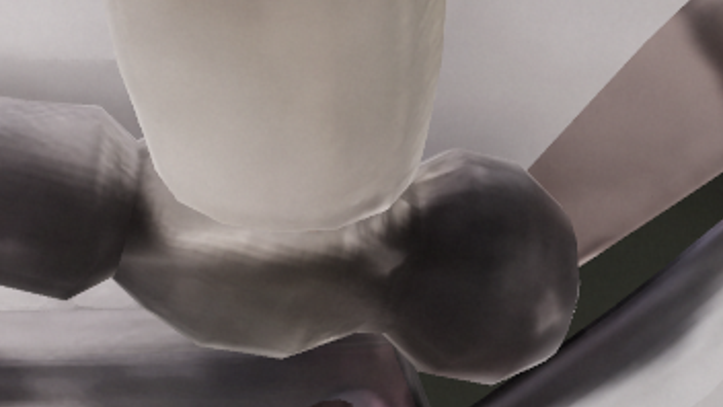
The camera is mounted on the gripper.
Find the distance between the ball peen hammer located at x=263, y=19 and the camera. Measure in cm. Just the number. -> 14.7
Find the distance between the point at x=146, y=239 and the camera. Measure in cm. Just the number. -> 19.0
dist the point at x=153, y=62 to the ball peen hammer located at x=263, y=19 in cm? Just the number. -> 1.7
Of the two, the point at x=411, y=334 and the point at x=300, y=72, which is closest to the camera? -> point at x=300, y=72
